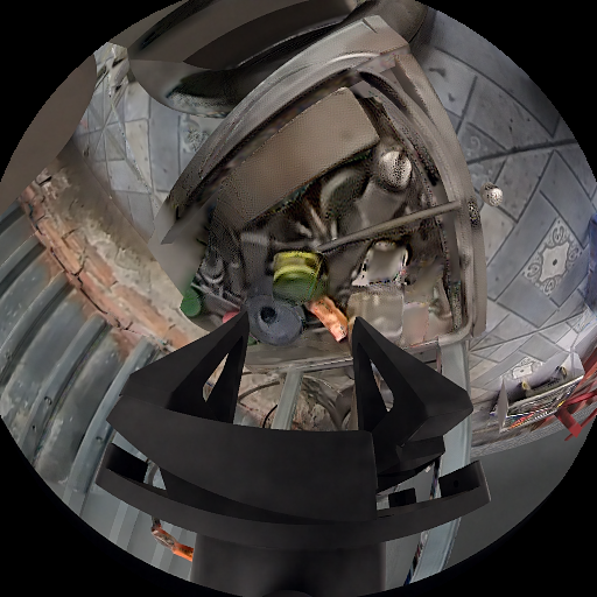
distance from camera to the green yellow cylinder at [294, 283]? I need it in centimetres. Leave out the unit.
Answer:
17.2
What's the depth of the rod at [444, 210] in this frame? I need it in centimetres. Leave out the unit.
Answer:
10.4
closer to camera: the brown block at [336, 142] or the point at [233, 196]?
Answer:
brown block at [336, 142]
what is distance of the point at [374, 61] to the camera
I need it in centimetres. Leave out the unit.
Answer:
6.5
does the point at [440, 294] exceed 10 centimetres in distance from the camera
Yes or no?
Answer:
yes
